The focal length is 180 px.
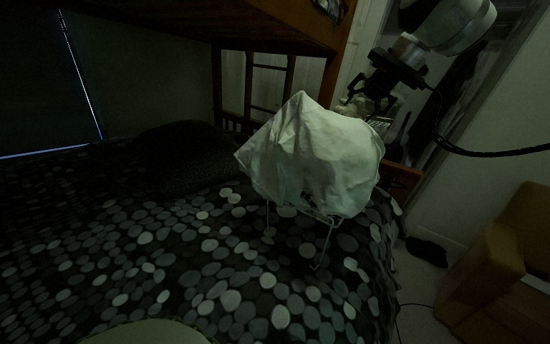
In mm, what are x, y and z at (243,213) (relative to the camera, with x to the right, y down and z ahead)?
(-126, 166, 718)

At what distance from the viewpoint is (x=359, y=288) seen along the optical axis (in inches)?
21.35

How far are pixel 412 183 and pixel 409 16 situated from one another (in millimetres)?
830

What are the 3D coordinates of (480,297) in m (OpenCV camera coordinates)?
(1.110, 0.676, 0.963)

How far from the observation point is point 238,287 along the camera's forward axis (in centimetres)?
44.8

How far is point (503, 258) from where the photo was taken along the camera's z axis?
88.7 centimetres

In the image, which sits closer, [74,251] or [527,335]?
[74,251]

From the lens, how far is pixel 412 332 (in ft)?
3.575

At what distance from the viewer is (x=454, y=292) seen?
1.046 meters

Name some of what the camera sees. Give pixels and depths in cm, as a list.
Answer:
- black speckled pillow (198,161): 78.5 cm
- white cloth (336,165): 35.0 cm

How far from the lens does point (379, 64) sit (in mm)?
453

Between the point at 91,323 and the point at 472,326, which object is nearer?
the point at 91,323

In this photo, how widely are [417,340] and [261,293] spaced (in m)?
1.285

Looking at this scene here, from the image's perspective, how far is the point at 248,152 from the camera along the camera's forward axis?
536 mm

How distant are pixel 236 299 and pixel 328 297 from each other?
23.9cm

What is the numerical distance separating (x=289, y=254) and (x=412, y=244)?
5.584 ft

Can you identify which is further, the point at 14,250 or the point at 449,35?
the point at 14,250

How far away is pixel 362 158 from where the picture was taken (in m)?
0.352
